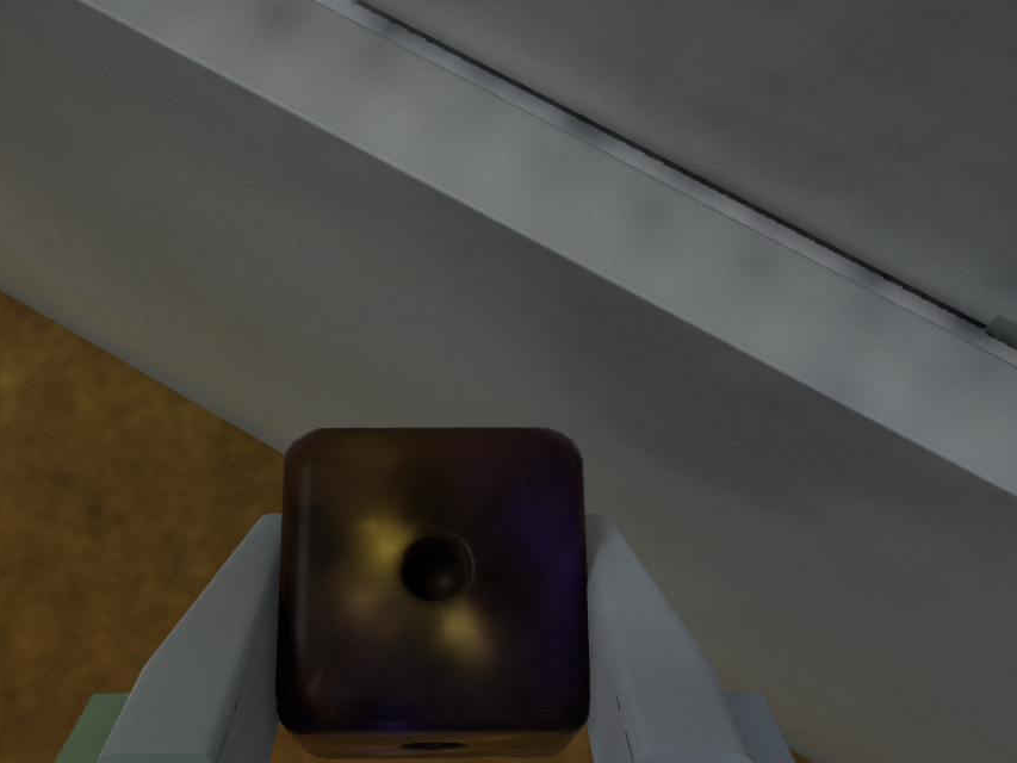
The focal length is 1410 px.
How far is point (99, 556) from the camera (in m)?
0.431
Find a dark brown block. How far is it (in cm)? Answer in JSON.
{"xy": [456, 538], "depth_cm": 16.7}
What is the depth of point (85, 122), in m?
0.269
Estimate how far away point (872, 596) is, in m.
0.261
